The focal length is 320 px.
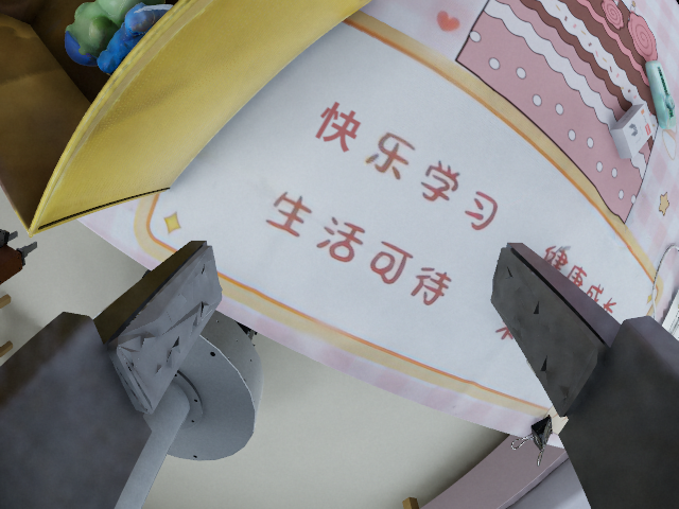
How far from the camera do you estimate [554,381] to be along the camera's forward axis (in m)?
0.04

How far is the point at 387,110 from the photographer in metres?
0.18

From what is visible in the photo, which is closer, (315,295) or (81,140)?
(81,140)

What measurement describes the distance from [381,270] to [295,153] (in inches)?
3.69

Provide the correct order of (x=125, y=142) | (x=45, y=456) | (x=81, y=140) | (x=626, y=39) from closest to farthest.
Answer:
(x=45, y=456) → (x=81, y=140) → (x=125, y=142) → (x=626, y=39)

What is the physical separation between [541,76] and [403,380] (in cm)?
25.7

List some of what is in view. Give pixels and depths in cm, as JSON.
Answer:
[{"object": "mint green mini cutter", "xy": [667, 113], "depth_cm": 16.4}, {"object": "black binder clip", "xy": [539, 434], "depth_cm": 27.6}, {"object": "small white box", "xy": [625, 128], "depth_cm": 17.0}]

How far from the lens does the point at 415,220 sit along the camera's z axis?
0.656ft

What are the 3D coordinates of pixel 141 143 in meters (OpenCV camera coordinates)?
(-0.080, -0.045, 0.106)

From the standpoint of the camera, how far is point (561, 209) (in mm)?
202

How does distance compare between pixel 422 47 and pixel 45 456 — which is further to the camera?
pixel 422 47

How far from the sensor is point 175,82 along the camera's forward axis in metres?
0.09

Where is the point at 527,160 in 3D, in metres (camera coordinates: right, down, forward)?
(0.133, -0.066, 0.191)

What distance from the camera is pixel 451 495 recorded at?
1152mm

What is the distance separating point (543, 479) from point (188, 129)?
147.4 cm

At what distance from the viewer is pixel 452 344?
22.9 cm

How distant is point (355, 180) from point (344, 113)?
42mm

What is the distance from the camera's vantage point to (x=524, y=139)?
186 millimetres
